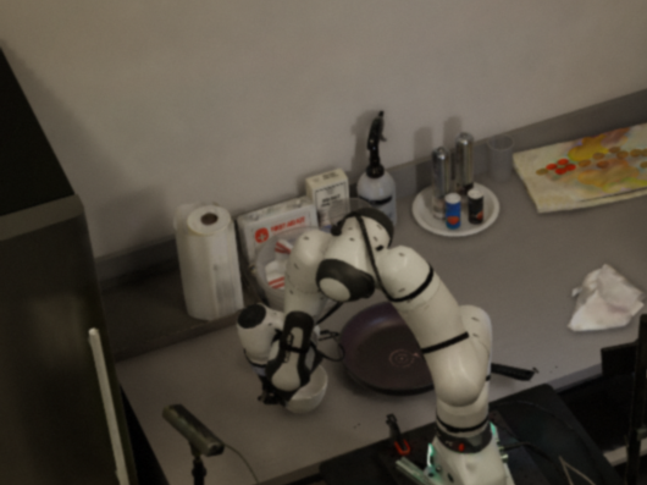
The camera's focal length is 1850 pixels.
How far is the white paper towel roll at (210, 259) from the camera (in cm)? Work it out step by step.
Actual size ≈ 14.4 cm
Edges: (179, 264), (237, 255)
Size in the image = sqrt((237 - 179)^2 + (264 - 255)^2) = 59 px
Depth = focal length * actual size / size in the image = 1850 * 14.4 / 59 = 451.5 cm
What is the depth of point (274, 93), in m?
4.58
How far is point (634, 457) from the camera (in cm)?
403.5
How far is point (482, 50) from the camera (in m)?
4.77
